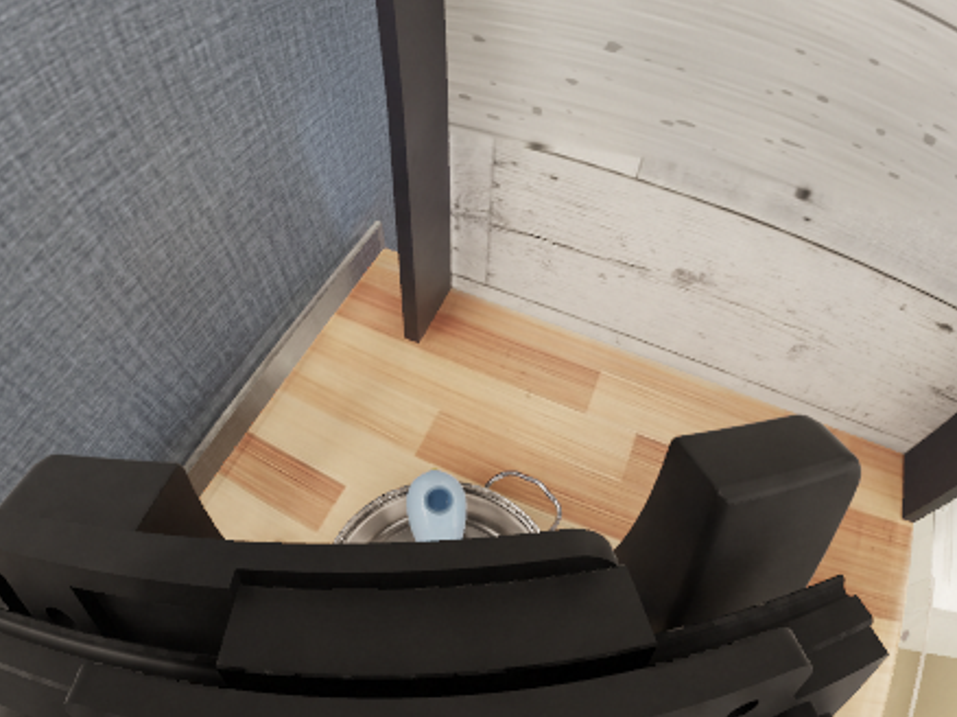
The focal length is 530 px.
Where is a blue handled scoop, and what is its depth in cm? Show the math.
Location: (446, 521)
Edge pixels: (406, 506), (464, 506)
Apparent span = 464 - 406 = 58 px
Actual span ≈ 2.4 cm
Depth = focal length · actual span / apparent span = 530 · 2.4 / 58 = 21.9 cm
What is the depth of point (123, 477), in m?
0.04
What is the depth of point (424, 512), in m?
0.20
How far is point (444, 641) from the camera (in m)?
0.03
